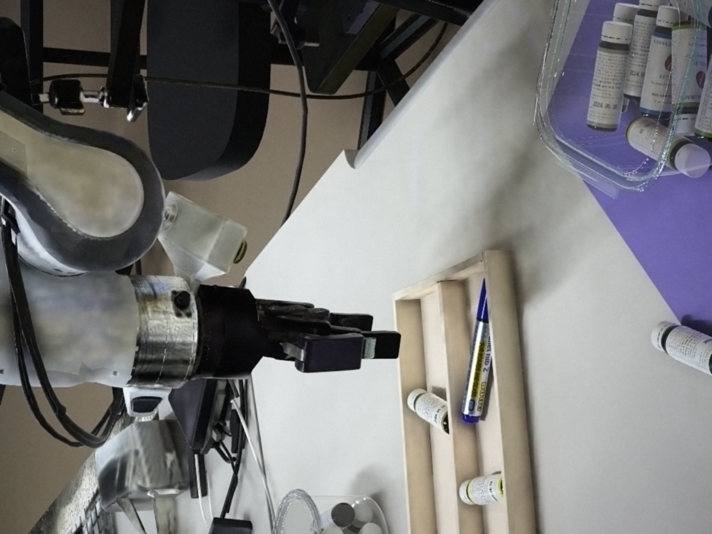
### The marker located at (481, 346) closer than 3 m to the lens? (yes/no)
yes

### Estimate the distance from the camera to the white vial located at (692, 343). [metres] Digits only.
1.15

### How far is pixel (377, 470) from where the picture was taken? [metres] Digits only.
1.66

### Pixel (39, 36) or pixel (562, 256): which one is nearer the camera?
pixel (562, 256)

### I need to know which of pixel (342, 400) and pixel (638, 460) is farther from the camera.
pixel (342, 400)

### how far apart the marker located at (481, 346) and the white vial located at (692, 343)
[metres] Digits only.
0.31

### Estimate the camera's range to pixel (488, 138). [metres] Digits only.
1.47

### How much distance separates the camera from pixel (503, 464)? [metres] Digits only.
1.38

